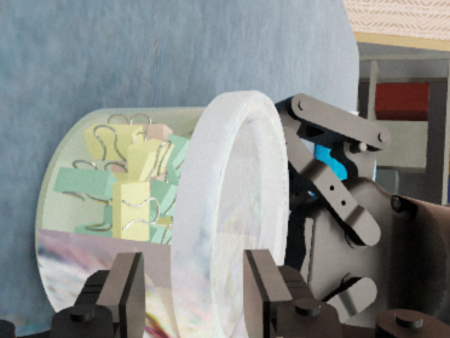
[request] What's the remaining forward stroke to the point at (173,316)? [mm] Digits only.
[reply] 21
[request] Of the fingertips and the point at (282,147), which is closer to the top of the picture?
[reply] the point at (282,147)
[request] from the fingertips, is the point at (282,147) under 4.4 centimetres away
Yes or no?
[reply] no
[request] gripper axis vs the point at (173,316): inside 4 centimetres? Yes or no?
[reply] yes
